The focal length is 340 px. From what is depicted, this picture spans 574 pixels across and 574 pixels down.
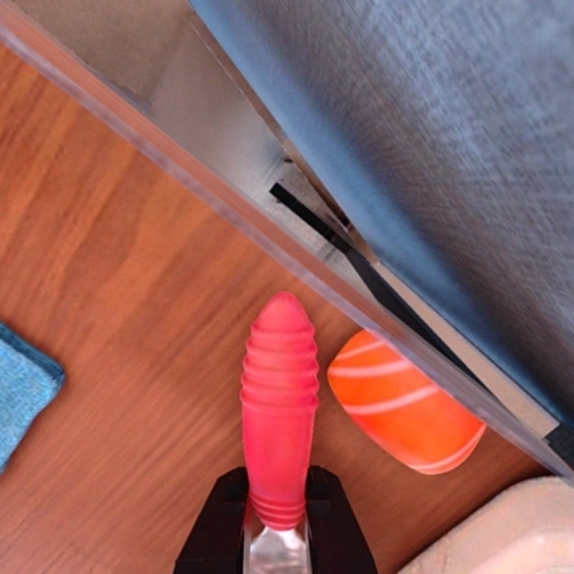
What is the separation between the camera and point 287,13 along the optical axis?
7.30 inches

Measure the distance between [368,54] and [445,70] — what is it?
48mm

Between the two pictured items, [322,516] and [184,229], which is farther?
[184,229]

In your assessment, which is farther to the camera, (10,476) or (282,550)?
(10,476)

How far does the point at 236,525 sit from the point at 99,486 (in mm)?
95

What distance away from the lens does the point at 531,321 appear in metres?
0.17

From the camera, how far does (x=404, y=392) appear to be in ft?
0.35

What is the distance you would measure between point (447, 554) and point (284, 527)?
0.08 m

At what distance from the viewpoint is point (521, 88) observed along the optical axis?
7.6cm

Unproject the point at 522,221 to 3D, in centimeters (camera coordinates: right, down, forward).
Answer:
(7.8, -2.2, 11.4)

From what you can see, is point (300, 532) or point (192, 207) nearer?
point (192, 207)

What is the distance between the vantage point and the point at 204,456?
14.8cm

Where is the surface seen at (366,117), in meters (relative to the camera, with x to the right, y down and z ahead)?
(0.043, -0.091, 0.185)

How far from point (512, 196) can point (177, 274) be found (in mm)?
115

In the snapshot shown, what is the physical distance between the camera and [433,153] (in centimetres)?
14.0

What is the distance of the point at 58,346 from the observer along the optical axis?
135 mm

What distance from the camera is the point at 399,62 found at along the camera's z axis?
11.5 cm
